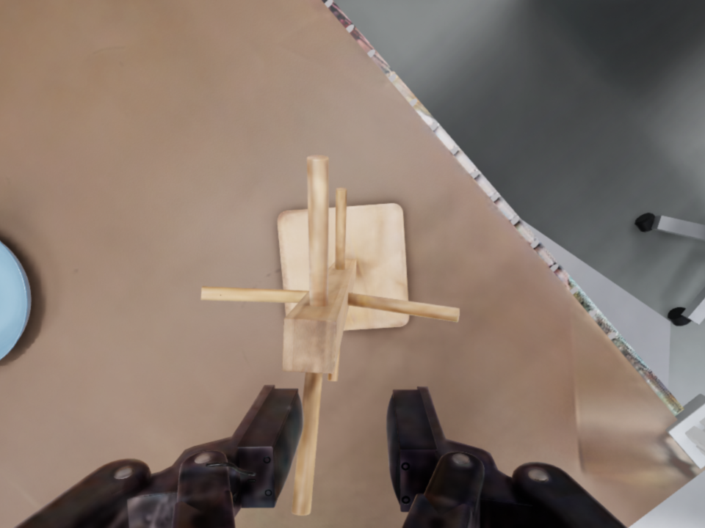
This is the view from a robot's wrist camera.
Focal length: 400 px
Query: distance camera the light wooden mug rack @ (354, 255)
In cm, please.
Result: approx. 50.7 centimeters
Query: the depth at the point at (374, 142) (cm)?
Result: approx. 50.5 centimeters
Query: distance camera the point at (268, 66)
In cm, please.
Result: approx. 50.2 centimeters
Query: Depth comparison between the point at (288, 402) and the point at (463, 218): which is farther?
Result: the point at (463, 218)
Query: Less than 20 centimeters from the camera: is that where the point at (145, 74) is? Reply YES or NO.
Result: NO
